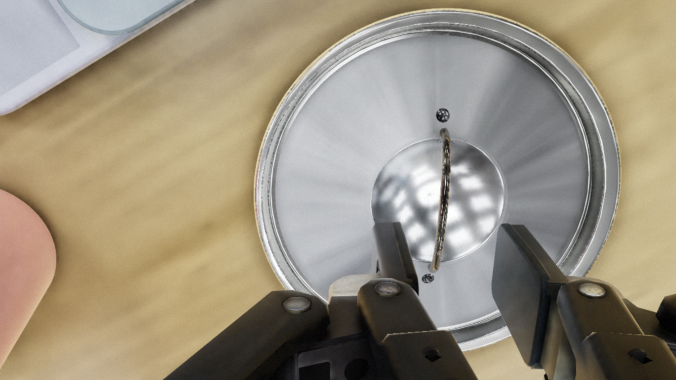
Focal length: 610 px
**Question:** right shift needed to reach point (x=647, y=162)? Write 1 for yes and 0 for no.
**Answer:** 1

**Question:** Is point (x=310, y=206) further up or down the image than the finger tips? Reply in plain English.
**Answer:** Point (x=310, y=206) is further up in the image.

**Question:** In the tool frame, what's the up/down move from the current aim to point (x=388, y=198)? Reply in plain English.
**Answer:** Point (x=388, y=198) is 0.3 cm up.

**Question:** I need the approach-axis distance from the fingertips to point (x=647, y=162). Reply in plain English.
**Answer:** 4.4 cm forward.

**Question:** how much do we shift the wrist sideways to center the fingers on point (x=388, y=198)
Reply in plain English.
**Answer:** Around 1.3 cm left.

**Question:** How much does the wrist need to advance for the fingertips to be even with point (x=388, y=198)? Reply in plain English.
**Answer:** 4.0 cm from the fingertips.

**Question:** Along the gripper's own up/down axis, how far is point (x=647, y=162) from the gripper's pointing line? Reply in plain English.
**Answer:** It's 1.4 cm up.

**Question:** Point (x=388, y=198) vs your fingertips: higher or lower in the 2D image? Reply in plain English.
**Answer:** Point (x=388, y=198) is higher in the 2D image.

